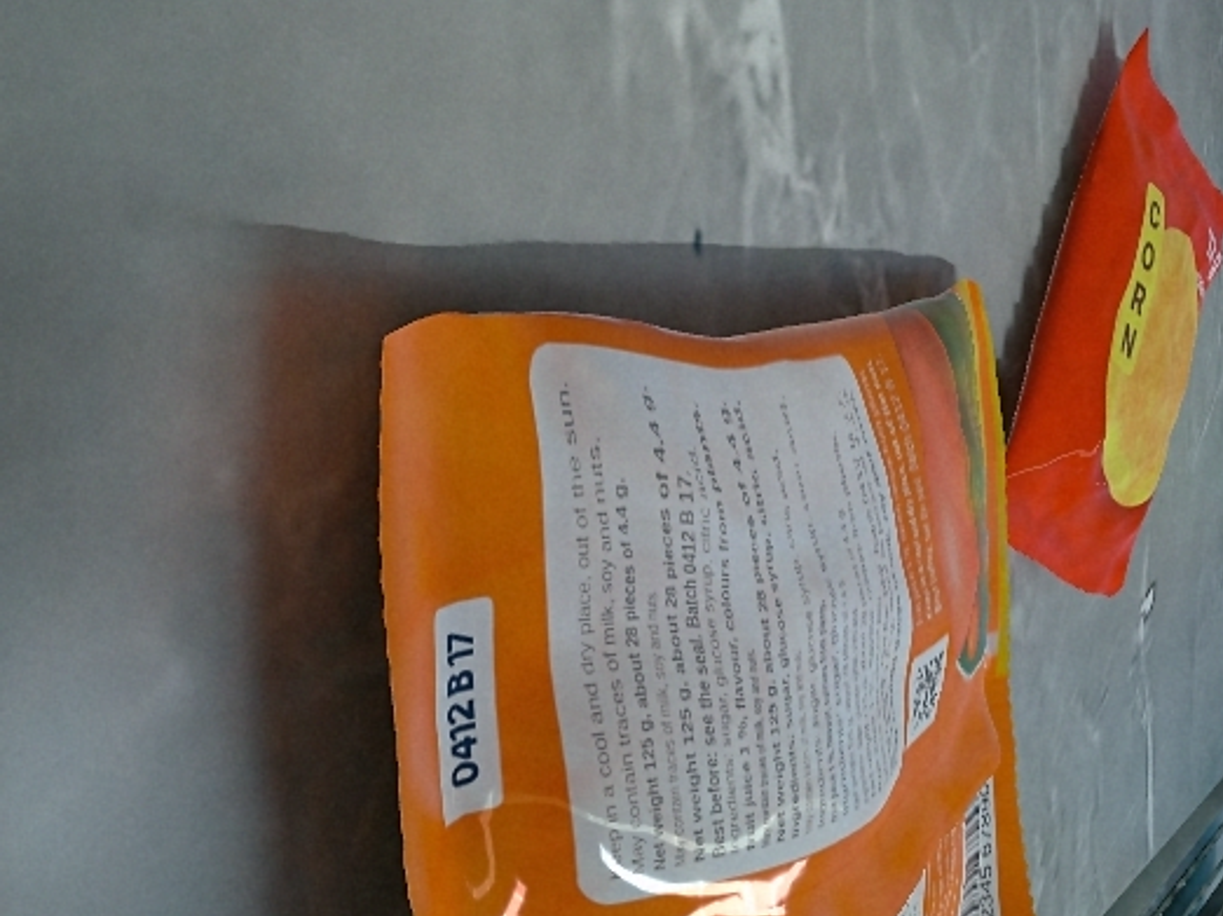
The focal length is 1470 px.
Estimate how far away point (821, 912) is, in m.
0.164
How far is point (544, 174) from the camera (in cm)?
14.8
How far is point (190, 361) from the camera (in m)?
0.115
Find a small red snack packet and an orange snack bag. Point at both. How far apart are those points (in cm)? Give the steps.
Small red snack packet: at (1135, 172), depth ~ 29.2 cm
Orange snack bag: at (673, 572), depth ~ 14.4 cm
Difference across the image ~ 10.8 cm
Depth difference = 29.2 - 14.4 = 14.8 cm
Total distance = sqrt(difference across the image**2 + depth difference**2) = sqrt(10.8**2 + 14.8**2) = 18.3 cm
